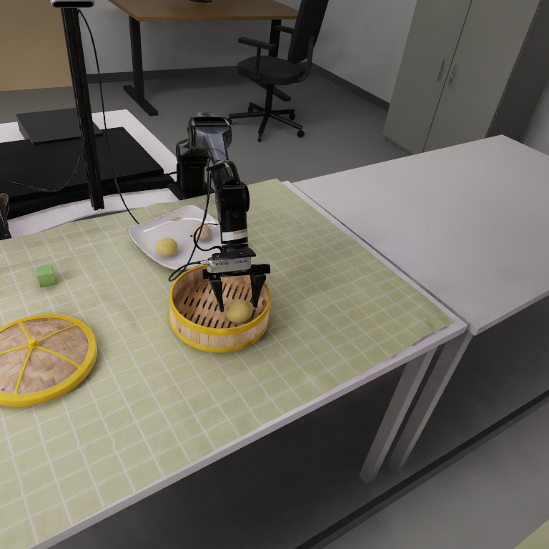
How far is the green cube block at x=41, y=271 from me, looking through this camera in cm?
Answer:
Approximately 106.2 centimetres.
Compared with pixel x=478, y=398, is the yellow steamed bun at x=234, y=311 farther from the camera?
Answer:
No.
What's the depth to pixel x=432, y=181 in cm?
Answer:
Approximately 171.2 centimetres.
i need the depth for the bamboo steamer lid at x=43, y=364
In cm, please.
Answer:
Approximately 86.9 centimetres.
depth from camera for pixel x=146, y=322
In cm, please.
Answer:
Approximately 102.4 centimetres.
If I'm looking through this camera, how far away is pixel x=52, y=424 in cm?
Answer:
Approximately 81.3 centimetres.
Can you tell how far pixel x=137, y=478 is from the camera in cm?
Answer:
Approximately 75.7 centimetres.
